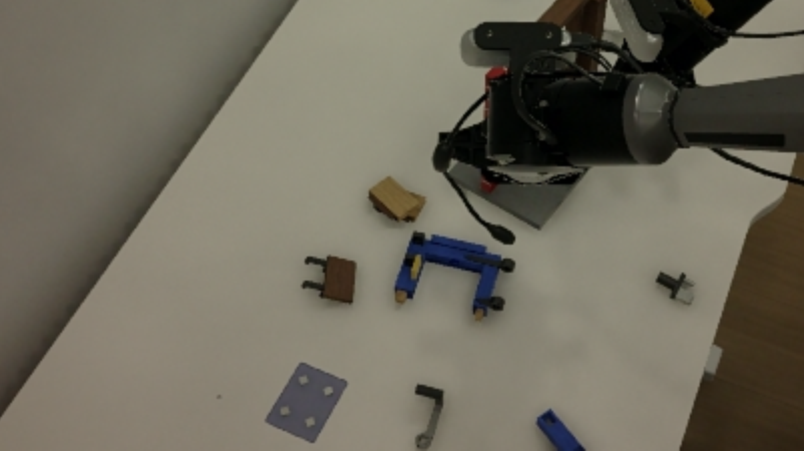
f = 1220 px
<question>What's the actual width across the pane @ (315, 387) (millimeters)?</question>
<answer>52mm</answer>
